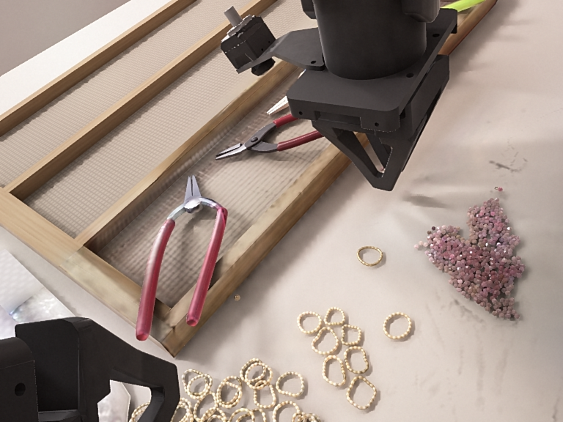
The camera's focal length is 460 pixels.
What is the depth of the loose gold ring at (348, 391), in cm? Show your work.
True size ≈ 1.6 cm
Edges: (352, 405), (369, 381)
Apparent size = √((369 - 352)² + (405 - 381)²) = 29 px
Depth = focal length · true size / apparent size = 460 · 1.6 / 29 = 25.4 cm
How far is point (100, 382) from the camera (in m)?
0.12
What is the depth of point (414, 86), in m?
0.24
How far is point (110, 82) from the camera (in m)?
0.56
